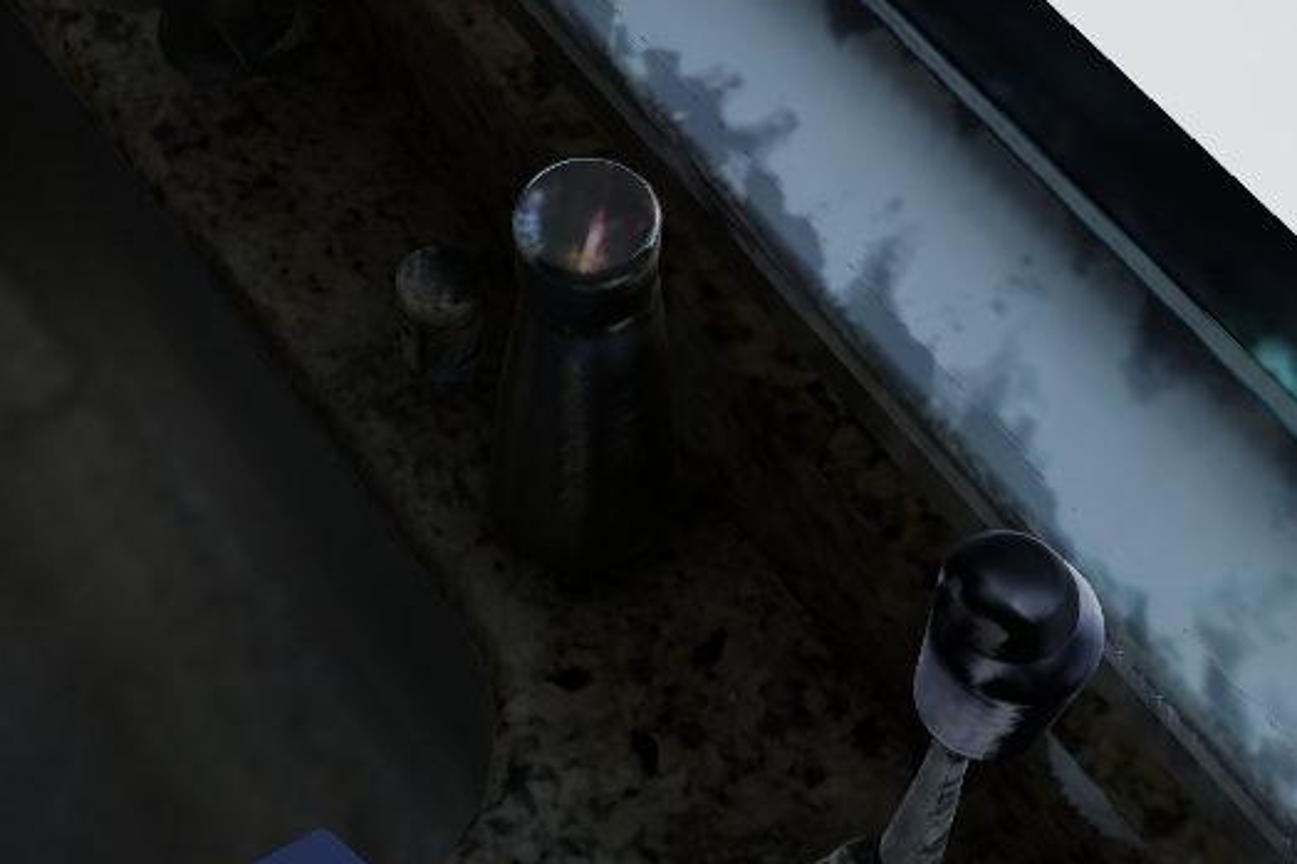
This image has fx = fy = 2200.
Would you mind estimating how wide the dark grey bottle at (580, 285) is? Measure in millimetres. 58
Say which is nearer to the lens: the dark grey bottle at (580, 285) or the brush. brush
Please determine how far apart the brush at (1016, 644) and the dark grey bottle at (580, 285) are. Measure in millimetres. 234
